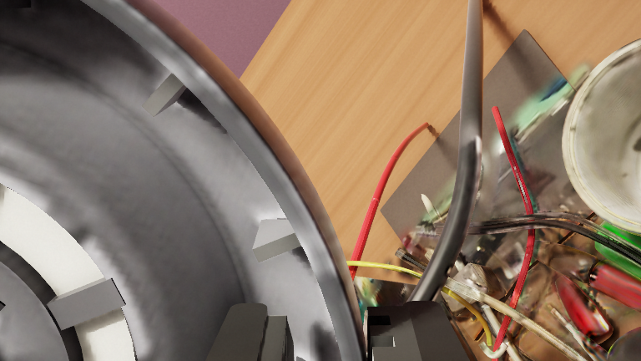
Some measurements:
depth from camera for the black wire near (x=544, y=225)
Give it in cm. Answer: 30.0 centimetres
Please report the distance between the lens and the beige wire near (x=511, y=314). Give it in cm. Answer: 32.7 centimetres
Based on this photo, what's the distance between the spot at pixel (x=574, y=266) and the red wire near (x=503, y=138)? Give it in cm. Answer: 7.2 centimetres
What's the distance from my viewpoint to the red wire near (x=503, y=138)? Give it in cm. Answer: 34.2 centimetres
